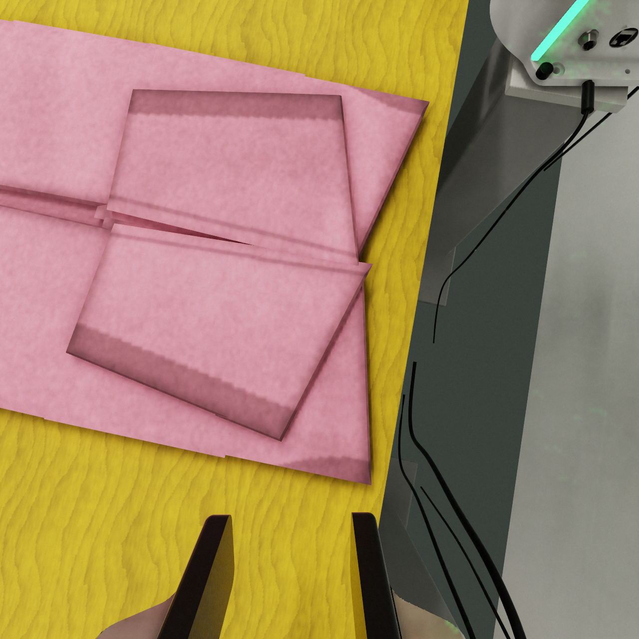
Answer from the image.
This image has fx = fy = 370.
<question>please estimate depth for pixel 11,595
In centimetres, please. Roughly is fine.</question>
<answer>15 cm.</answer>
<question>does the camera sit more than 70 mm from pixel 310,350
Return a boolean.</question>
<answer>true</answer>
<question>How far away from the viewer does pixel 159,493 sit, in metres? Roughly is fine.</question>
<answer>About 0.16 m.</answer>
